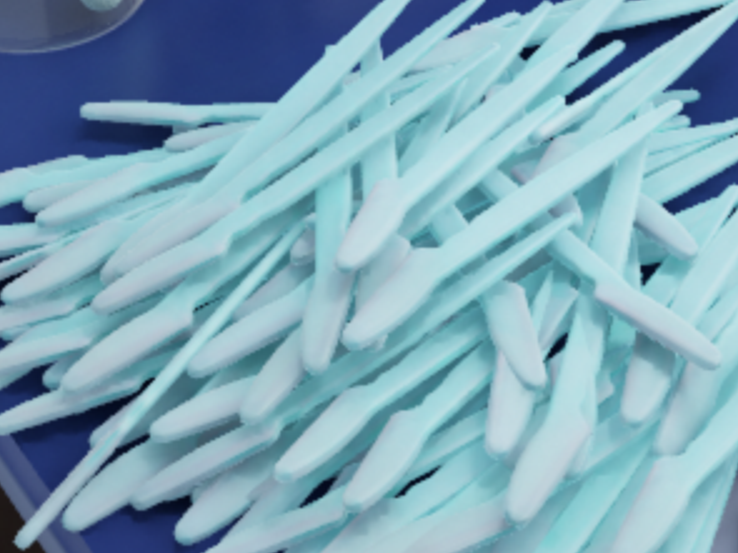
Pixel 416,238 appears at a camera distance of 24.0 inches.
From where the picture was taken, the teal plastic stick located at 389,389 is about 21.0 inches away.
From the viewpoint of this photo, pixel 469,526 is 19.7 inches away.
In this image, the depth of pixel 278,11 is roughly 28.6 inches.
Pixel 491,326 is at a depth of 21.5 inches.
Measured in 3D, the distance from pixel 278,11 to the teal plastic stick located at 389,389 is 9.3 inches.
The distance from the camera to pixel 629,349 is 21.9 inches.
